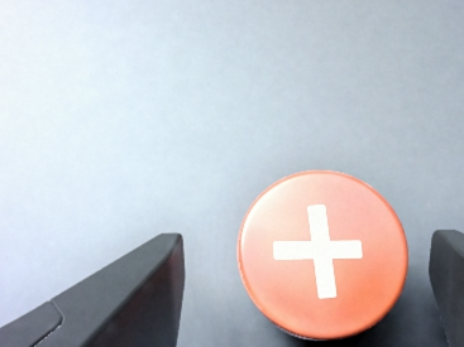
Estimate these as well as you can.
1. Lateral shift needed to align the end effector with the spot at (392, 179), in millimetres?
22 millimetres right
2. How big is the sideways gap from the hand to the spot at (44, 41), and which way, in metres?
0.06 metres left
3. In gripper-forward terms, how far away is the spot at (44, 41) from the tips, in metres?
approx. 0.05 metres
